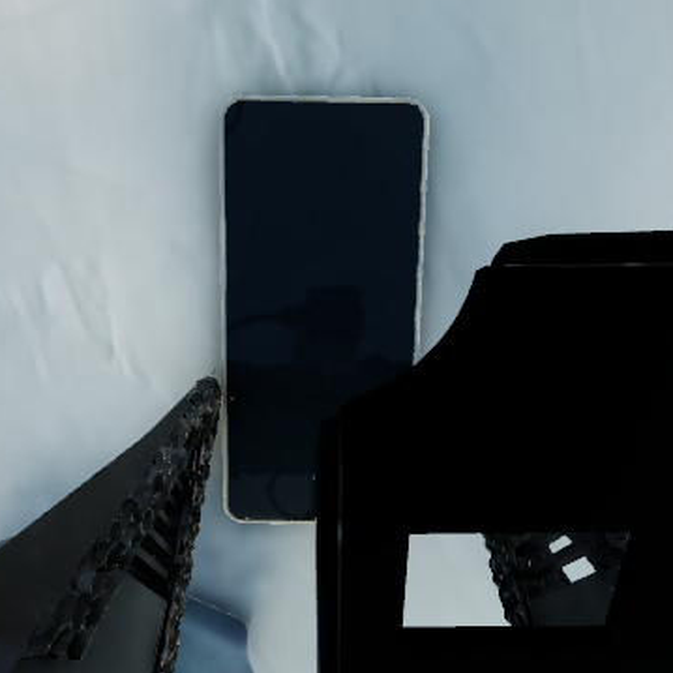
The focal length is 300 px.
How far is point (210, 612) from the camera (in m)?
0.14
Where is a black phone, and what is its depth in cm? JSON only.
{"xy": [364, 165], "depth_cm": 11.3}
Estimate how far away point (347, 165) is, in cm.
11.3
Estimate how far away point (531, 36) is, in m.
0.12
